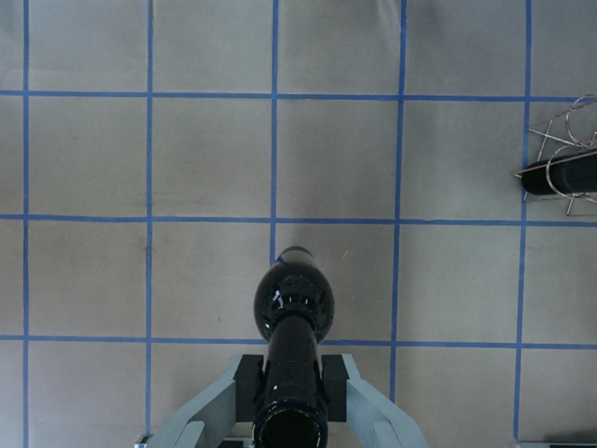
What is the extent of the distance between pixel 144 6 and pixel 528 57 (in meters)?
0.744

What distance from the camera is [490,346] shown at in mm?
365

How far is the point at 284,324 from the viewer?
4.29 inches

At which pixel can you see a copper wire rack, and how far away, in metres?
(572,137), 0.301 metres

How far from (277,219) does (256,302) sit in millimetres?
227

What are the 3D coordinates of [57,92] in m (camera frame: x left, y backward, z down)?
(0.466, -0.361, -0.253)

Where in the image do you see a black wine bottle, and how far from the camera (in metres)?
(283, 300), 0.131 metres

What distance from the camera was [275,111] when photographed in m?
0.361

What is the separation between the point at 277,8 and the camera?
0.358m

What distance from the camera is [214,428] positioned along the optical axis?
0.068 m

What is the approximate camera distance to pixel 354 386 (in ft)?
0.239

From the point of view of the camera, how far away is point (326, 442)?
0.207 ft

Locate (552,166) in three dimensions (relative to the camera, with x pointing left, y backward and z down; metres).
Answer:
(-0.422, -0.310, -0.096)

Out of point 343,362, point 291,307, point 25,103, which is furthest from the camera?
point 25,103

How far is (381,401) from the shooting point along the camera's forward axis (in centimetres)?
6.6

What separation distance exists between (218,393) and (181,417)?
12 mm

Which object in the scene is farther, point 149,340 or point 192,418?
point 149,340

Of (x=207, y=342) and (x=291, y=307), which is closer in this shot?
(x=291, y=307)

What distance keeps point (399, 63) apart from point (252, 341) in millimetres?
610
